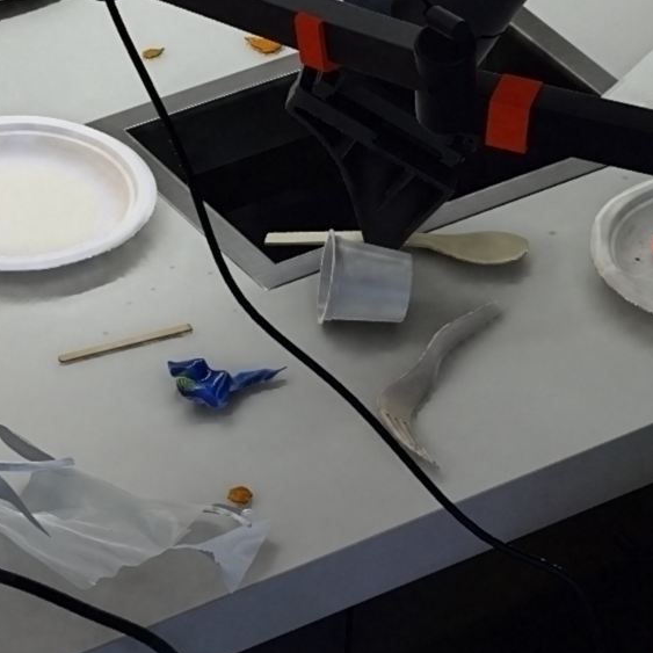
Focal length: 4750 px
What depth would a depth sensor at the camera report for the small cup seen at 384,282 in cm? 251cm.
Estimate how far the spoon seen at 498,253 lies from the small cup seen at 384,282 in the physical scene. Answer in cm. 10cm.
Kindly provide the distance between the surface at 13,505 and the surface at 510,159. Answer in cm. 85cm.
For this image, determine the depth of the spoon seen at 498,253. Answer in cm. 259cm.
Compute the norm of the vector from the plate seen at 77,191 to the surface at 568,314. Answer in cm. 29cm.
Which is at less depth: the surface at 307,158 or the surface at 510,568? The surface at 510,568.
